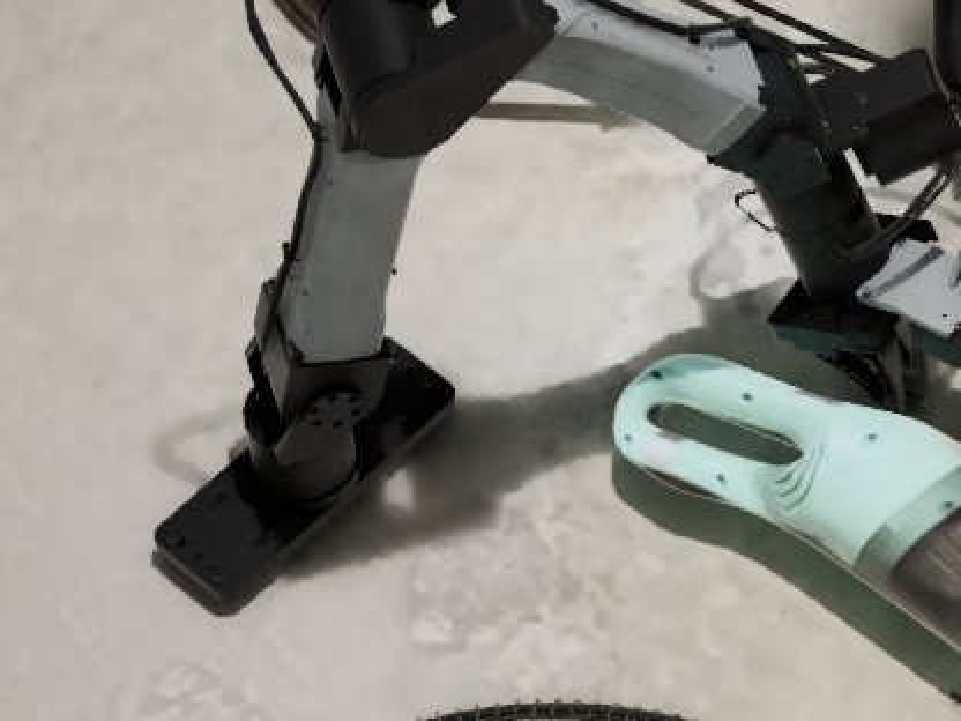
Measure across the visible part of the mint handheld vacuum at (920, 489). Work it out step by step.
Real size ≈ 10.2 cm
Opposite edges: (866, 582), (951, 439)
Size in pixels = √((951 − 866)² + (582 − 439)²) = 166 px
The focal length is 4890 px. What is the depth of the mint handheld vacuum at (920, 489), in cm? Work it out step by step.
Distance from the camera = focal length × real size ÷ size in pixels = 4890 × 10.2 ÷ 166 = 300.5 cm
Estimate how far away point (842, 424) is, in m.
2.904
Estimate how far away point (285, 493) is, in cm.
295.2
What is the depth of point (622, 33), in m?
2.719
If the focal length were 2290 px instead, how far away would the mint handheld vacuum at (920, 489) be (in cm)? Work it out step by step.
Distance from the camera = focal length × real size ÷ size in pixels = 2290 × 10.2 ÷ 166 = 140.7 cm
